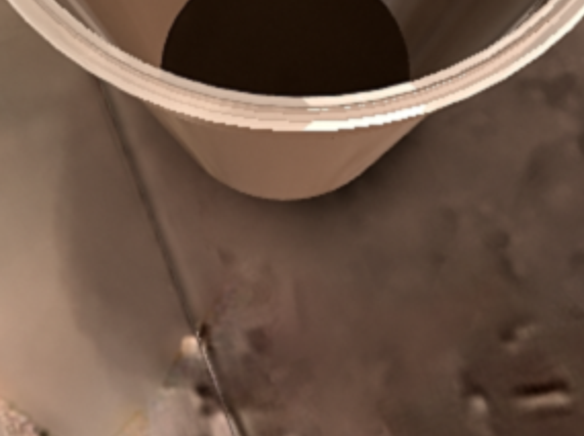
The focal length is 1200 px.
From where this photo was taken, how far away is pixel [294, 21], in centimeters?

20.0

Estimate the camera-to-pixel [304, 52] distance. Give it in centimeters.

19.9

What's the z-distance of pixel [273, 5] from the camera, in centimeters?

20.0

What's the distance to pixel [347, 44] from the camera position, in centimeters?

19.9

